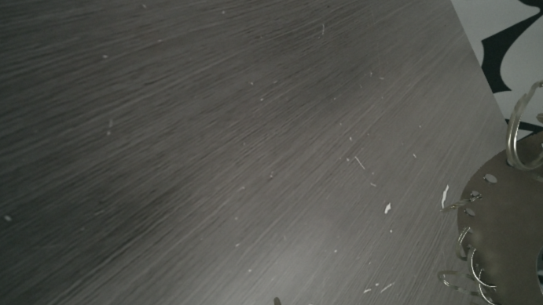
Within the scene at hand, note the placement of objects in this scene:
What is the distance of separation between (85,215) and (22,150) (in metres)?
0.042

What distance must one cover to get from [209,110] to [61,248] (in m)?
0.108

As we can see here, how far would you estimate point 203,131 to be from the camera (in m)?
0.162

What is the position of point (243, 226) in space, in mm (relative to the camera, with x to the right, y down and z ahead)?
(-19, 51, 163)

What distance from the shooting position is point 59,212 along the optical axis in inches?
4.78

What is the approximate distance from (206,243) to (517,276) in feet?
0.504

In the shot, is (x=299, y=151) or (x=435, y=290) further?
(x=435, y=290)

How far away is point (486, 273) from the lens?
0.106 m

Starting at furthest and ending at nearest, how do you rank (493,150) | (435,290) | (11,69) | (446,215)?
(493,150) → (446,215) → (435,290) → (11,69)

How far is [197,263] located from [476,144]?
1.398 feet

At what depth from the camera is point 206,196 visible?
0.155 meters

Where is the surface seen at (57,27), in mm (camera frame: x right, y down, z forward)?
(-116, -68, 136)

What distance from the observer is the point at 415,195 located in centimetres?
26.0

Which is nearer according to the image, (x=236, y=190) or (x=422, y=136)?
(x=236, y=190)

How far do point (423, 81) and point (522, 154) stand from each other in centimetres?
28.7

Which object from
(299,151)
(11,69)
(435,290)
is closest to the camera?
(11,69)

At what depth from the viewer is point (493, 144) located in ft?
1.258

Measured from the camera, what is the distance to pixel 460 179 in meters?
0.312

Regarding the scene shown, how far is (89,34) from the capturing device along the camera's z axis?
142 millimetres

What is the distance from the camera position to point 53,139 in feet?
0.412

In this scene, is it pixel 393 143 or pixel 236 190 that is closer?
pixel 236 190

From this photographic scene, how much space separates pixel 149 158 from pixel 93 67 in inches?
2.33

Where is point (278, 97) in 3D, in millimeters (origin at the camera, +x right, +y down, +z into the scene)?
(6, -45, 196)
